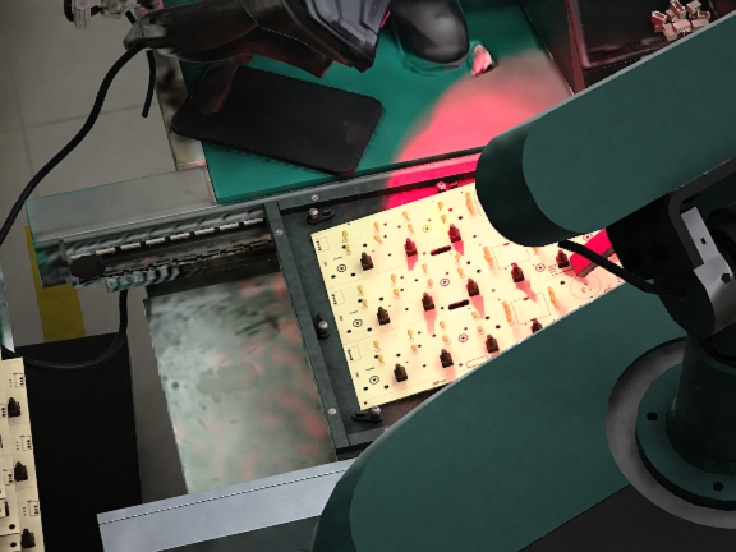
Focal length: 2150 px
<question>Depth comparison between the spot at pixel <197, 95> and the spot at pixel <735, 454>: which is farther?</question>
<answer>spot at pixel <197, 95></answer>
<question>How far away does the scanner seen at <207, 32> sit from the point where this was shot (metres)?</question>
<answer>1.60</answer>
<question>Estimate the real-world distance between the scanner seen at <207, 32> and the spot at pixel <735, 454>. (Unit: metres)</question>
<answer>0.87</answer>
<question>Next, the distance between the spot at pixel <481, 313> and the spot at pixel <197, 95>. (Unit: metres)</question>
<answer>0.29</answer>
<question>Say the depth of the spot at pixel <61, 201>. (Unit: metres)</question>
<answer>1.64</answer>
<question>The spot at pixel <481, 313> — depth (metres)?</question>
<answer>1.55</answer>
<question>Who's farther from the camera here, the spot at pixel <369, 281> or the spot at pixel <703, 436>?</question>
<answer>spot at pixel <369, 281></answer>
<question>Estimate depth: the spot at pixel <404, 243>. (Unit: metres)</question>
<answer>1.60</answer>
